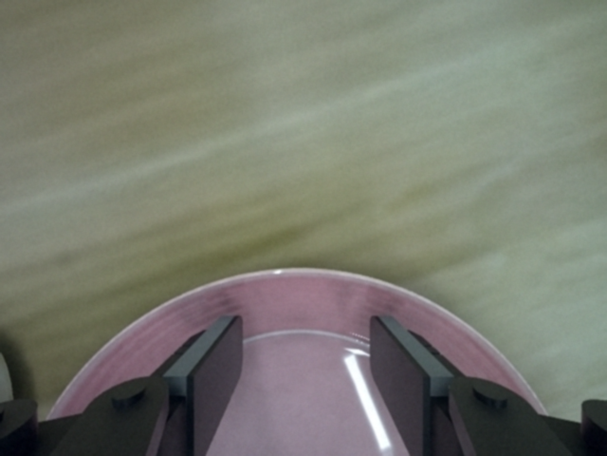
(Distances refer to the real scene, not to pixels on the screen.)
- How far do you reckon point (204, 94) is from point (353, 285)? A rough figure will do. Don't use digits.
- ten centimetres
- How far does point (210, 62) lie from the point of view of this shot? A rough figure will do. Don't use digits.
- eleven centimetres
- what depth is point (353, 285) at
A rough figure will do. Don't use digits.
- eight centimetres
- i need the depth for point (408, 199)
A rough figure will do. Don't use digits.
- ten centimetres
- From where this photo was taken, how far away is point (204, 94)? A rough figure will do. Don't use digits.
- ten centimetres
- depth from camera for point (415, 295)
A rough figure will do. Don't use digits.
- eight centimetres
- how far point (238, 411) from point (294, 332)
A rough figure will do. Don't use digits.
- four centimetres
